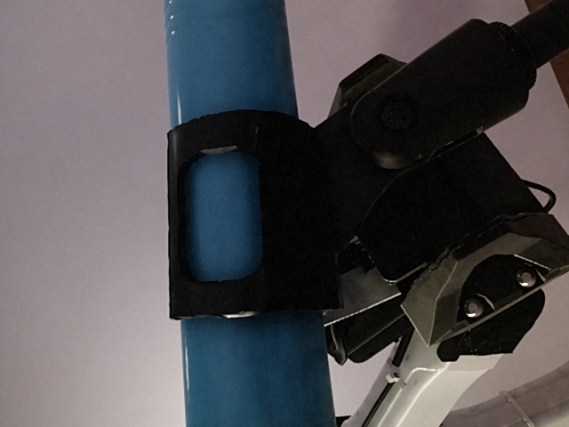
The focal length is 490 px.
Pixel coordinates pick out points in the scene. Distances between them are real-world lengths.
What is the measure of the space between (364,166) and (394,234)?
10.0cm

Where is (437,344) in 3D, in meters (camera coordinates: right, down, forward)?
(0.108, 0.093, 0.343)

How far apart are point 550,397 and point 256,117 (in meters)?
0.507

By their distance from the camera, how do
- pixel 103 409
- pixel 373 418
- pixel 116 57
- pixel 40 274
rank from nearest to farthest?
pixel 373 418, pixel 116 57, pixel 40 274, pixel 103 409

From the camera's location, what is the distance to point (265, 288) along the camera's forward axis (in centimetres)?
9.7

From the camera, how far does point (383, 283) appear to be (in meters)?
0.232

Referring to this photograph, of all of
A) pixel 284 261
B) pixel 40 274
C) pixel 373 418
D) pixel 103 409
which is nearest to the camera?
pixel 284 261

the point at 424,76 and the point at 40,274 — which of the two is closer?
the point at 424,76

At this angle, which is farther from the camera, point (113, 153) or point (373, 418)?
point (113, 153)

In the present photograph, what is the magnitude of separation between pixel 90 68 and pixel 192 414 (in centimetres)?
57.9

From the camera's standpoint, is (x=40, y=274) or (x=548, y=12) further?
(x=40, y=274)

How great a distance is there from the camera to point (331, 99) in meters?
0.629

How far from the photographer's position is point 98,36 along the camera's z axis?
0.582m

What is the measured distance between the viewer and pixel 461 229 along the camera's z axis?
0.671 feet

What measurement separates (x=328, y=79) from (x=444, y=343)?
0.392 metres

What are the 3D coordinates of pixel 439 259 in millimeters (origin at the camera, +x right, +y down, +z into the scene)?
(45, 13, 139)

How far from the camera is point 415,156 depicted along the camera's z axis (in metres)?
0.109

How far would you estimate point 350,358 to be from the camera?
32.4cm

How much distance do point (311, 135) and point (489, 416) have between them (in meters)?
0.472

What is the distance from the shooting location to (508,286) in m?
0.175

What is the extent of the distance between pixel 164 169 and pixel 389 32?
1.104ft

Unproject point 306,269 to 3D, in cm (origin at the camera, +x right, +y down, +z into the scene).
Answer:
(0.5, 1.2, 10.3)

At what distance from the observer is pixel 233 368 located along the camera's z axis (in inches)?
3.84
